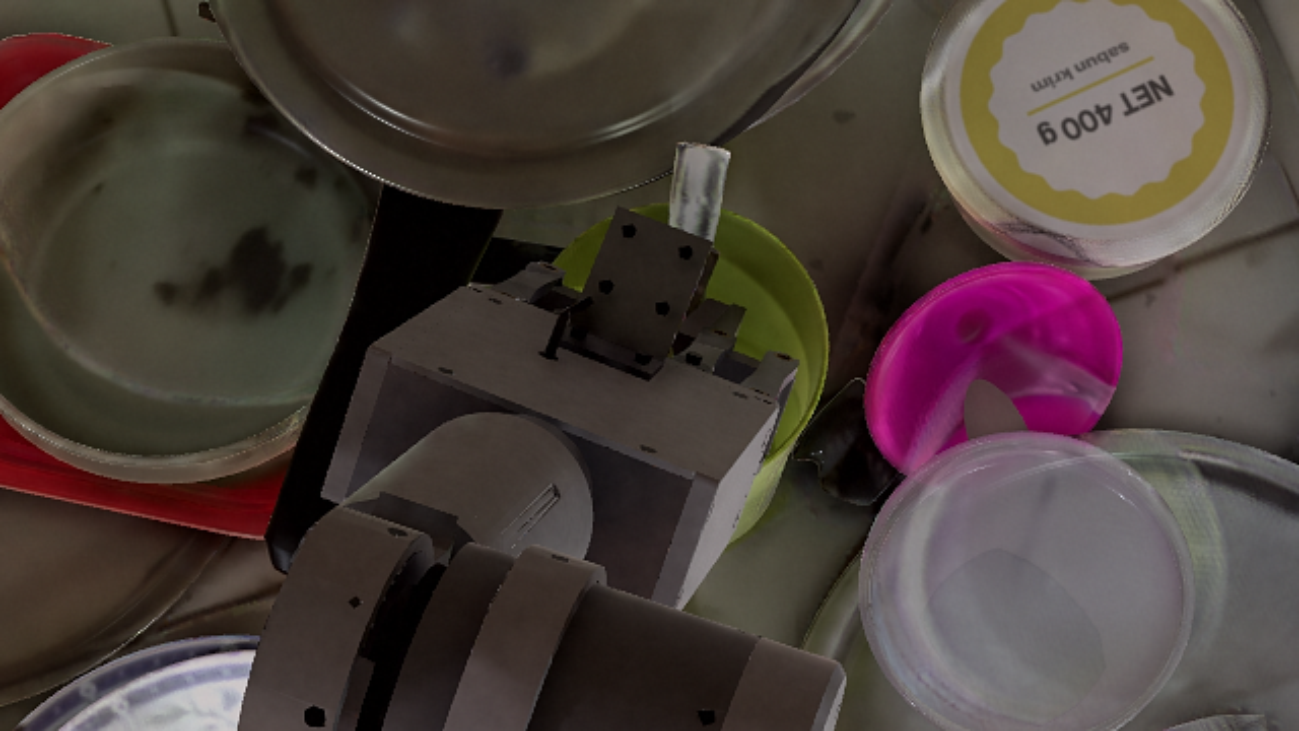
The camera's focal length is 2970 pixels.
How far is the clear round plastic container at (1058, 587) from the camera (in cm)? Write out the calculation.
True size ≈ 10.8 cm
Edges: (859, 580), (1195, 580)
Apparent size = 1195 − 859 = 336 px
Distance from the camera = focal length × true size / apparent size = 2970 × 10.8 / 336 = 95.5 cm
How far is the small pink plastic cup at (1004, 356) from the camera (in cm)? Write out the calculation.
True size ≈ 8.9 cm
Edges: (864, 389), (1120, 329)
Apparent size = √((1120 − 864)² + (389 − 329)²) = 263 px
Distance from the camera = focal length × true size / apparent size = 2970 × 8.9 / 263 = 100.5 cm
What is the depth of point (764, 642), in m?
0.55
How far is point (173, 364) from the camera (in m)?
1.01
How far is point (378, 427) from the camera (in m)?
0.71
